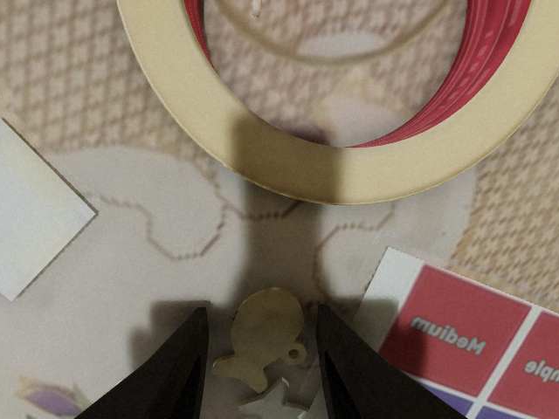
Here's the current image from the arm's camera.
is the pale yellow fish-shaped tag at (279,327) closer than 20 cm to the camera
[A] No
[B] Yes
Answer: B
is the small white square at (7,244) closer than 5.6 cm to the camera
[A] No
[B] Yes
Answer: A
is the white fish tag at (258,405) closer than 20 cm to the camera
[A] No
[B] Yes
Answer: B
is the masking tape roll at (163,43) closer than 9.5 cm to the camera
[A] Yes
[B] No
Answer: A
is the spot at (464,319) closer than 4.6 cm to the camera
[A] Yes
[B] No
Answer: B
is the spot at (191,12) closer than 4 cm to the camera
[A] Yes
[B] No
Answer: B
